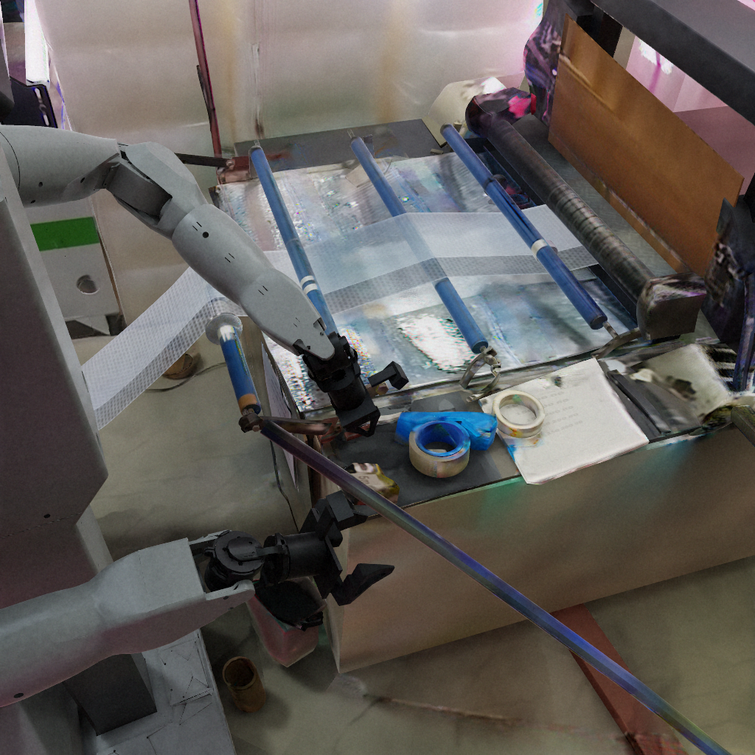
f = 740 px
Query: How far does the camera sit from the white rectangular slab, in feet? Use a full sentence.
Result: Seen from the camera, the white rectangular slab lies at a depth of 4.5 ft.
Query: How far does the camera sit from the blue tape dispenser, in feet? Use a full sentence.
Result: Seen from the camera, the blue tape dispenser lies at a depth of 4.4 ft.
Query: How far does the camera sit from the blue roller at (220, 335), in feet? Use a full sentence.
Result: Seen from the camera, the blue roller at (220, 335) lies at a depth of 4.7 ft.
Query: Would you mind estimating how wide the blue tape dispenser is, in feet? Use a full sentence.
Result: The blue tape dispenser is approximately 0.5 ft in width.
